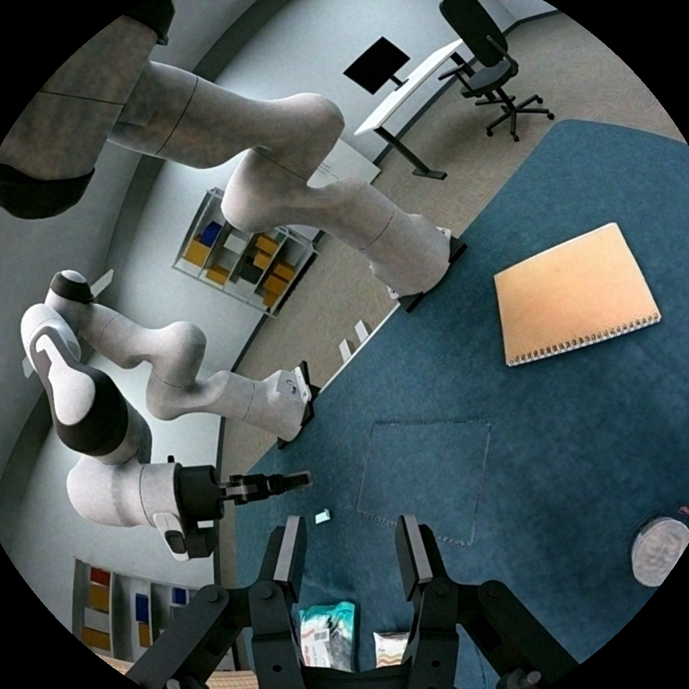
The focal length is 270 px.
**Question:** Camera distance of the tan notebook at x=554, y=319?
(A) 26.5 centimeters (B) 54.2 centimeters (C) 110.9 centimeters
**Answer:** A

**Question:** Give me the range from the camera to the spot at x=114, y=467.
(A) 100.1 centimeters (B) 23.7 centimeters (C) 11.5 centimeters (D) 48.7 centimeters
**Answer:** B

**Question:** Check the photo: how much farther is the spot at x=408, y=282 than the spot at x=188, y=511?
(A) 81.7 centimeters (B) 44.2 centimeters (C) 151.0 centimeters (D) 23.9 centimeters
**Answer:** D

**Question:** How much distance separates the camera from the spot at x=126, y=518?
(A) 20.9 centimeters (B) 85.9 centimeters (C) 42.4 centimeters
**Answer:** A

